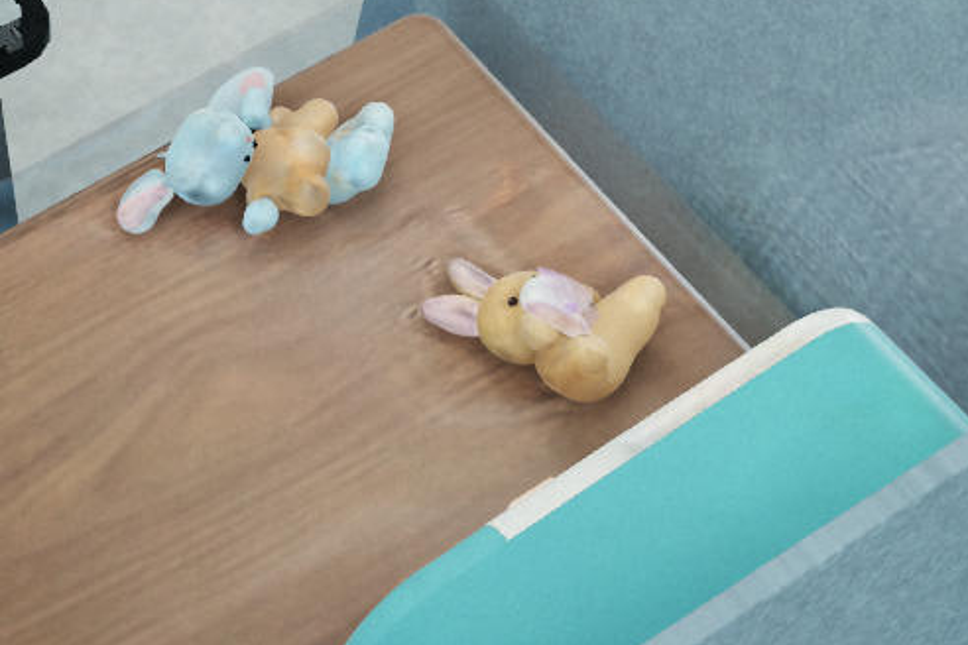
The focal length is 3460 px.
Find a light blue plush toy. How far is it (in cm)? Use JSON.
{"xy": [302, 181], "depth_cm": 129.3}
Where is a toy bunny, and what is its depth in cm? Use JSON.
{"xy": [563, 343], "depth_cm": 124.9}
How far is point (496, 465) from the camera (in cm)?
124.9
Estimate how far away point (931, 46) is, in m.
1.23
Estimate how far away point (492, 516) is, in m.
1.24
